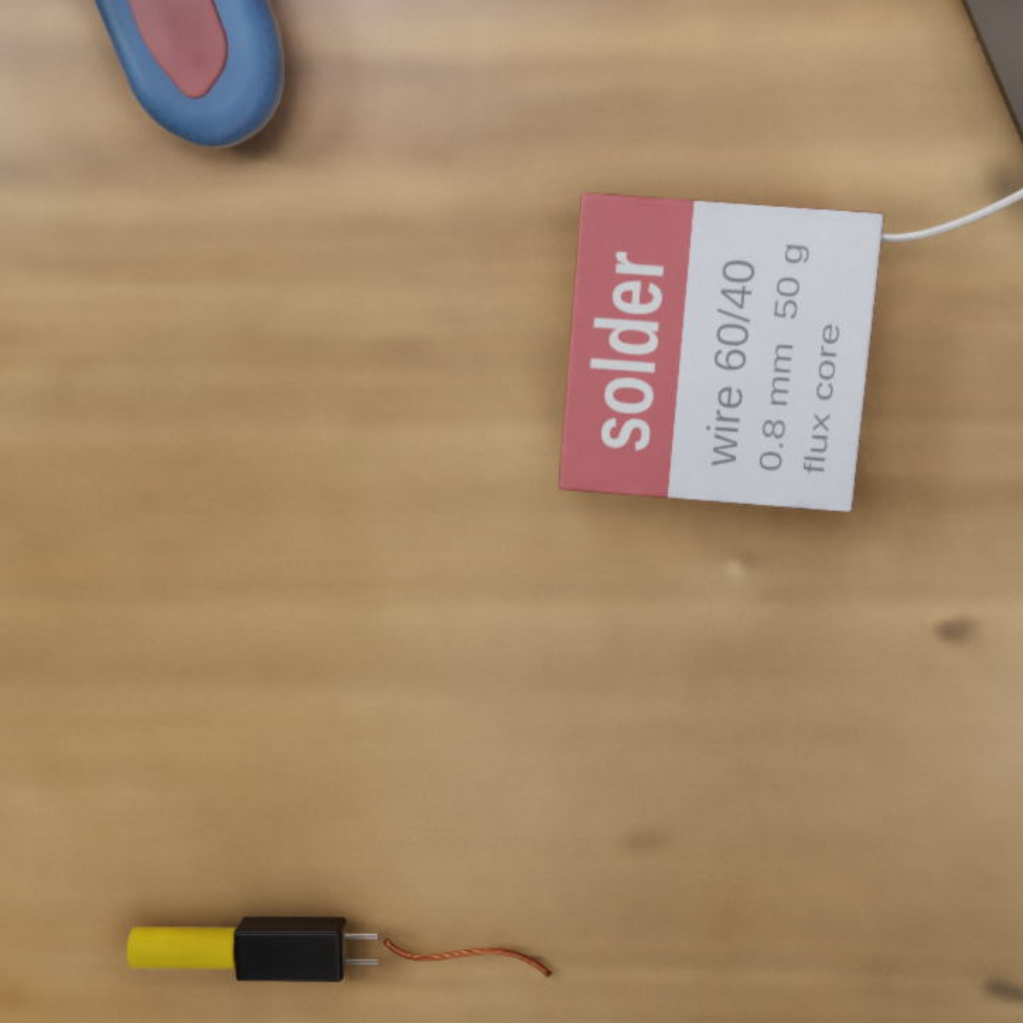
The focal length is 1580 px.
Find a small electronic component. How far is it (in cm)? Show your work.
Position in the image: (156, 950)
Edge pixels: (127, 949), (347, 949)
Apparent size = 347 - 127 = 220 px
True size ~ 3.3 cm
Depth = focal length * true size / apparent size = 1580 * 3.3 / 220 = 23.7 cm
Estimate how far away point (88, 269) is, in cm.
22.3
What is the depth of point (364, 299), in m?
0.221
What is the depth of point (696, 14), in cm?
21.2
